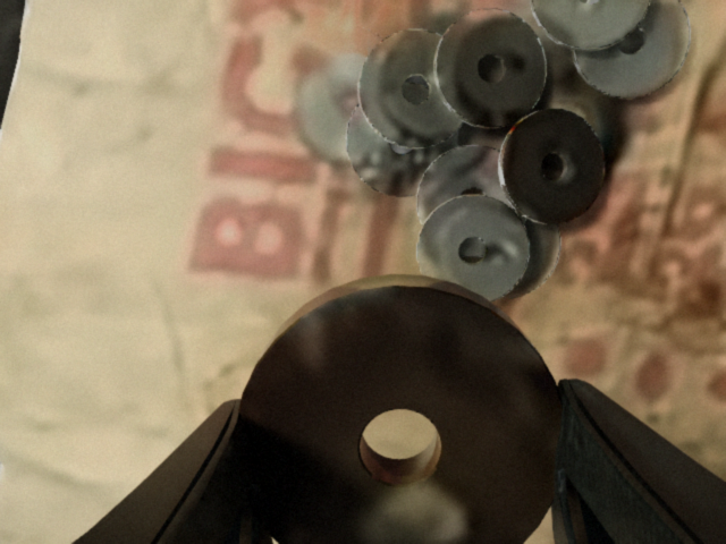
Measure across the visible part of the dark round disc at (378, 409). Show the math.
Real size ≈ 4.3 cm
Edges: (239, 409), (562, 409)
Apparent size = 562 - 239 = 323 px
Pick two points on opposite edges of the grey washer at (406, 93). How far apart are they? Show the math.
Real size ≈ 2.8 cm
Edges: (391, 34), (420, 148)
Apparent size = √((420 - 391)² + (148 - 34)²) = 118 px
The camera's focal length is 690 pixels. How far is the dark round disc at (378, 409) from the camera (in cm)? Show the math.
Distance = focal length × real size / apparent size = 690 × 4.3 / 323 = 9.2 cm
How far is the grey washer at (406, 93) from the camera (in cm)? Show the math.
Distance = focal length × real size / apparent size = 690 × 2.8 / 118 = 16.4 cm
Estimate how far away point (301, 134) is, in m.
0.17
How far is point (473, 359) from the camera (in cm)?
9.0
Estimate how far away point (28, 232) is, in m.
0.17
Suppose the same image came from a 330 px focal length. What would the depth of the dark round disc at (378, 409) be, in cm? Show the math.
Distance = focal length × real size / apparent size = 330 × 4.3 / 323 = 4.4 cm
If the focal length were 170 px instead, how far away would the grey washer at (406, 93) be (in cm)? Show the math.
Distance = focal length × real size / apparent size = 170 × 2.8 / 118 = 4.0 cm
